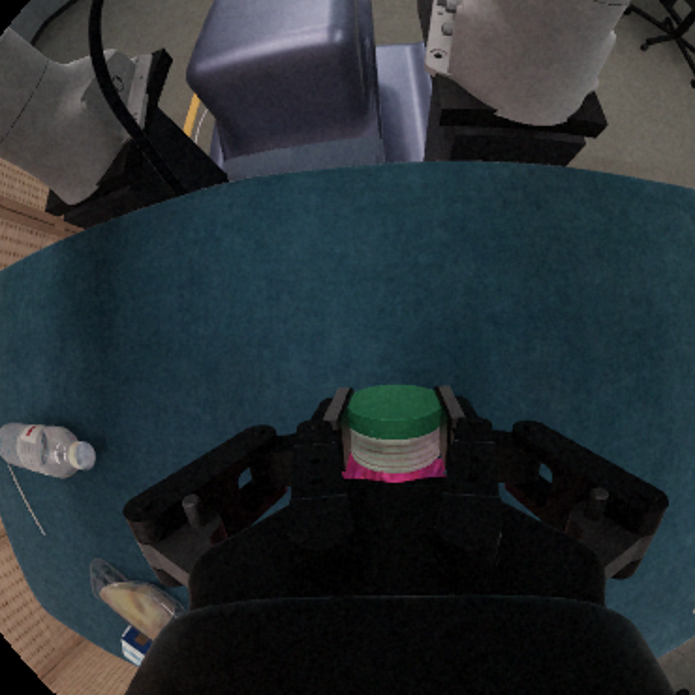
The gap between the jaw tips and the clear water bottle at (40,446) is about 40 cm.
